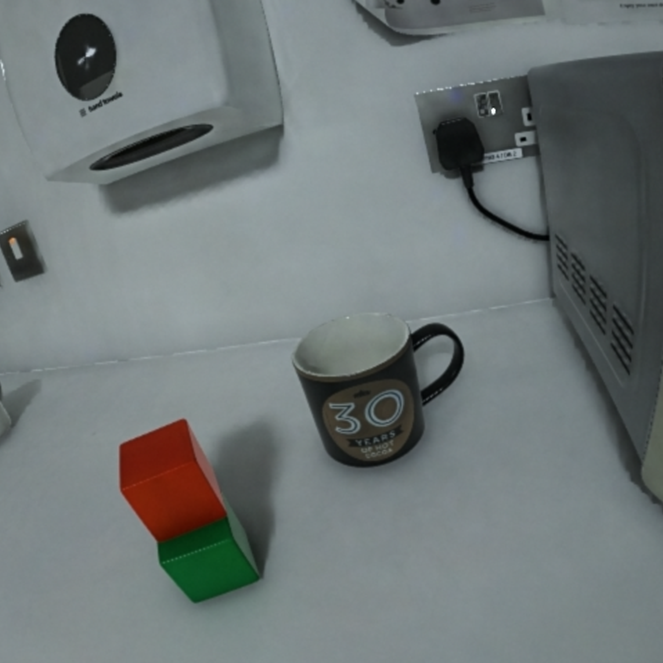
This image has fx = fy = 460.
Of the black mug at [359, 349] and the red cube at [159, 497], is the latter farther from the camera?
=> No.
Say how far the green cube at [212, 547] is from the red cube at [159, 497]. [inches] Answer in a sentence.
=> The vector from the green cube at [212, 547] to the red cube at [159, 497] has a length of 1.7 inches.
What distance separates point [489, 112] from the black mug at [359, 349]? [inches] Answer in a sentence.
=> Between point [489, 112] and the black mug at [359, 349], the distance is 10.6 inches.
From this vantage point, how far off is the green cube at [212, 547]? [inches] Answer in a sentence.
=> The distance between the lens and the green cube at [212, 547] is 9.6 inches.
How far from the camera would you say point [364, 93] is? [inches] Answer in a sentence.
=> Measured from the camera, point [364, 93] is 16.3 inches away.
What is the distance between point [364, 93] and point [281, 619], measured point to point? [inches] Answer in a sentence.
=> Point [364, 93] and point [281, 619] are 17.9 inches apart.
So how far away from us is point [281, 619] in this picture? [inches] Answer in a sentence.
=> Relative to the camera, point [281, 619] sits at a depth of 9.5 inches.
Which is further into the scene, point [176, 147] or point [608, 622]? Answer in a sentence.
=> From the camera's viewpoint, the farther of point [176, 147] and point [608, 622] is point [176, 147].
